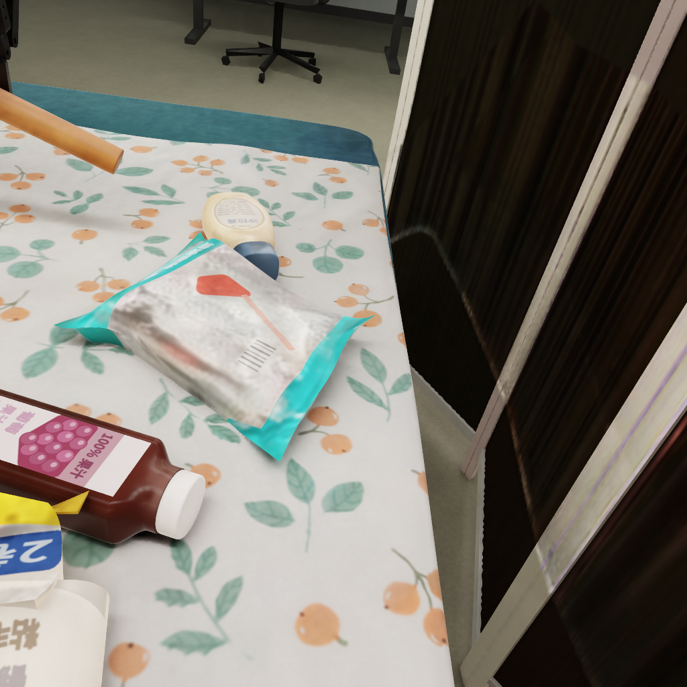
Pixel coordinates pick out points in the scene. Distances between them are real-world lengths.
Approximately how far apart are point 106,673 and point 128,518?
78 mm

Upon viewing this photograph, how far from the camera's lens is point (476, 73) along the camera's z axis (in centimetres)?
109.4

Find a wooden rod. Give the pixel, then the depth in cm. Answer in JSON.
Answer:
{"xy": [99, 150], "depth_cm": 55.0}

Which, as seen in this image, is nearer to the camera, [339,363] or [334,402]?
[334,402]

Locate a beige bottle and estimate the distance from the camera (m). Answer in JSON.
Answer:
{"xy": [245, 223], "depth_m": 0.601}

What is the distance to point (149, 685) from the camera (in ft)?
0.985

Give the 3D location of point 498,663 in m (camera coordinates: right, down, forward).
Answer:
(0.235, 0.488, 0.896)

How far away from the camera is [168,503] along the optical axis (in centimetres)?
34.3

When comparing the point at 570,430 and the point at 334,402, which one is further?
the point at 570,430

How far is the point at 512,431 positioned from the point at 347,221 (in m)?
0.595

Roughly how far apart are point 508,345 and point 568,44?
53.8 centimetres

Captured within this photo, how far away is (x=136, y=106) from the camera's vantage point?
93.1cm

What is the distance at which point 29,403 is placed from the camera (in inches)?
14.99

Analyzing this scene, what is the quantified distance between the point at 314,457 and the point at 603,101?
0.760 metres

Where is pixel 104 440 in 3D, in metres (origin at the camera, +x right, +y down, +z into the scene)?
(-0.148, 0.060, 0.366)

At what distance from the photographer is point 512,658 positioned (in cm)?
87.7

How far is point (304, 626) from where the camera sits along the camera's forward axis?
334 millimetres

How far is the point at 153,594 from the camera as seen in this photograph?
337 mm

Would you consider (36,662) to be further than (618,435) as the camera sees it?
No
